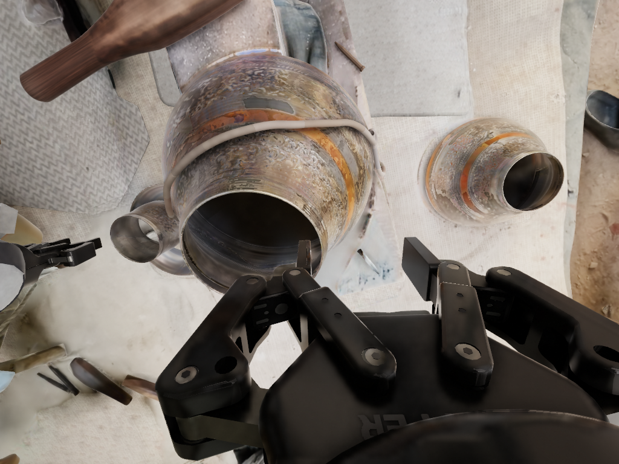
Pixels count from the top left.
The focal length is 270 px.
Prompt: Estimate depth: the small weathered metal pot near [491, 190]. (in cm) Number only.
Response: 52.2

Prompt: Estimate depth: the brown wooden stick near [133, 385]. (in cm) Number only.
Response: 83.0

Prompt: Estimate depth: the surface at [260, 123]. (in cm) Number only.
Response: 20.4

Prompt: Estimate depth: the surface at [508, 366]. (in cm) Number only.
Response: 7.3

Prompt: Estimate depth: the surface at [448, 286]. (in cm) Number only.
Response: 9.9

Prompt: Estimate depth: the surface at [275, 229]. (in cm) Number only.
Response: 40.4

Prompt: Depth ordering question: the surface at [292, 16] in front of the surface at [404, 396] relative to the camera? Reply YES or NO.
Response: NO.

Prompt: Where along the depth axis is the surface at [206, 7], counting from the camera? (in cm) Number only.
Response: 24.8

